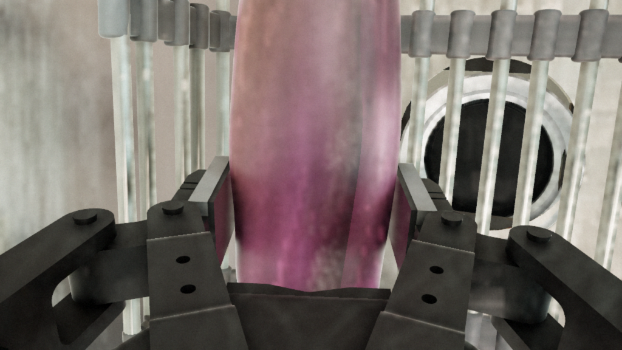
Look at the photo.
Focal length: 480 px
Q: If you stretched a string from the metal drying rack at <525, 36> straight to the surface at <381, 16>, how long would it be?
(A) 4.3 cm (B) 7.1 cm
A: B
Q: distance from the surface at <480, 123> to the surface at <10, 223>?
(A) 27.4 cm (B) 16.3 cm
A: A
Q: I'm trying to figure out if the surface at <99, 194> or the surface at <480, 123> is closer to the camera. Which?
(A) the surface at <99, 194> (B) the surface at <480, 123>
A: A
Q: The metal drying rack at <525, 36> is how far from the camera?
(A) 7.7 cm (B) 16.4 cm (C) 34.9 cm (D) 3.6 cm
A: B
Q: How far back from the lens is the surface at <10, 223>?
(A) 17.4 cm (B) 31.4 cm
A: A
Q: Taking the surface at <17, 304> as the closer one, how much farther is the surface at <381, 16>?
(A) 10.9 cm (B) 3.7 cm (C) 6.4 cm
A: B
